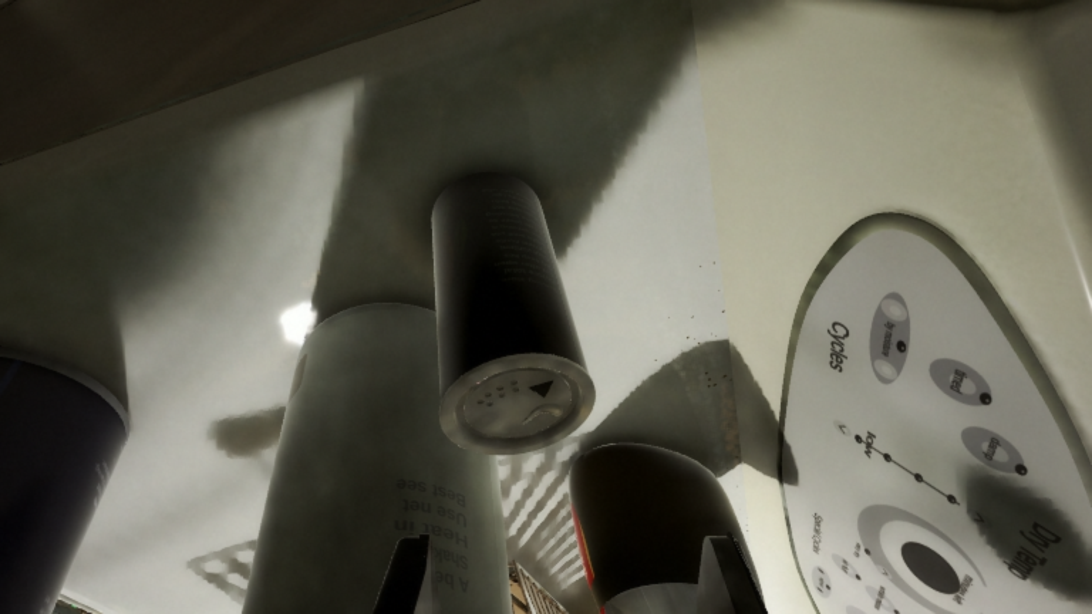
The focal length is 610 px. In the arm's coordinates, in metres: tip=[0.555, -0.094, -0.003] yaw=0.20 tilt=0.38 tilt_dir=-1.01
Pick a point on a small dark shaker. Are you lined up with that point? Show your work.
Small dark shaker: at (489, 319)
Where the gripper would land: (539, 397)
Offset right in the image ≈ -0.011 m
Offset up in the image ≈ 0.017 m
Image right, in the arm's axes = (cos(yaw), sin(yaw)) = (cos(0.20), sin(0.20)) = (0.980, 0.199)
Image up, in the arm's axes = (-sin(yaw), cos(yaw)) = (-0.199, 0.980)
Move = offset right * image right + offset up * image up = -0.011 * (0.980, 0.199) + 0.017 * (-0.199, 0.980) = (-0.014, 0.014) m
Target = tip + move = (0.555, -0.094) + (-0.014, 0.014) = (0.541, -0.080) m
Length of the move = sqrt((-0.014)^2 + 0.014^2) = 0.01980 m
Lined up (within 0.02 m)? 0.01980 < 0.02, so yes
